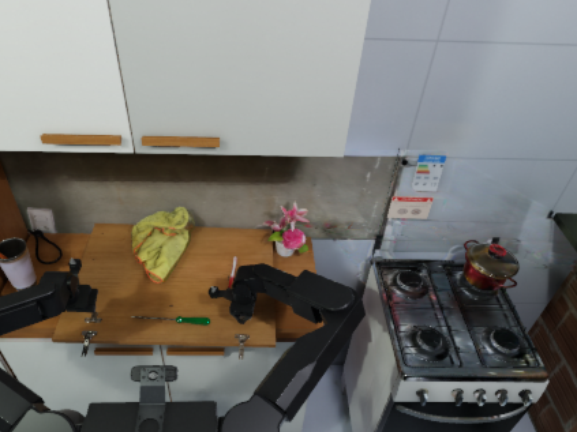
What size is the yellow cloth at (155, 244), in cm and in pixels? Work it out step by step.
Actual size ≈ 24.5 cm
Endpoints: (143, 265), (178, 207)
Size in the image = √((178 - 143)² + (265 - 207)²) = 68 px
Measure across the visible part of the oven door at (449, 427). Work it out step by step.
Actual size ≈ 46.8 cm
Endpoints: (378, 427), (512, 427)
Size in the image = 512 - 378 = 134 px
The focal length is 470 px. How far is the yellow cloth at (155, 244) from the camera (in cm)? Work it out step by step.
Depth = focal length · actual size / size in the image = 470 · 24.5 / 68 = 169.3 cm
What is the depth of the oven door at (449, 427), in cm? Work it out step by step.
Depth = focal length · actual size / size in the image = 470 · 46.8 / 134 = 164.1 cm
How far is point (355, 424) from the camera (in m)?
2.027
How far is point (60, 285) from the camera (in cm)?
112.3
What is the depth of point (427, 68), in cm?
137.2
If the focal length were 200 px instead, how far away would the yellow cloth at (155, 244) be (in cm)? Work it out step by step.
Depth = focal length · actual size / size in the image = 200 · 24.5 / 68 = 72.1 cm
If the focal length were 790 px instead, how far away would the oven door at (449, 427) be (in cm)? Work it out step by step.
Depth = focal length · actual size / size in the image = 790 · 46.8 / 134 = 275.9 cm
